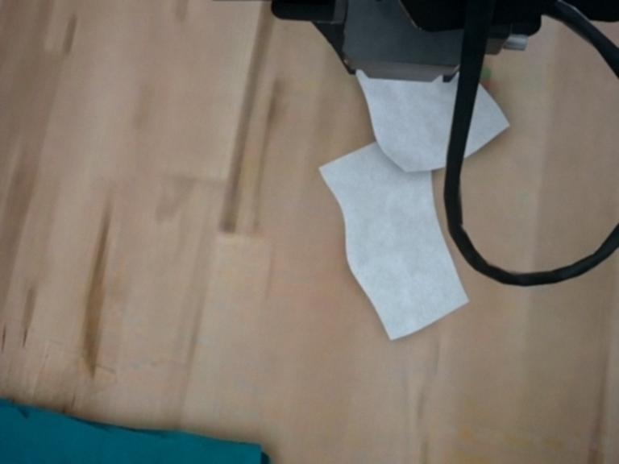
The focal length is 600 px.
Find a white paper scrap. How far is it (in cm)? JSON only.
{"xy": [410, 296], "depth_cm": 33.0}
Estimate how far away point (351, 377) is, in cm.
33.0
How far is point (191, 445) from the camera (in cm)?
31.3
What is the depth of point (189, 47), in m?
0.372
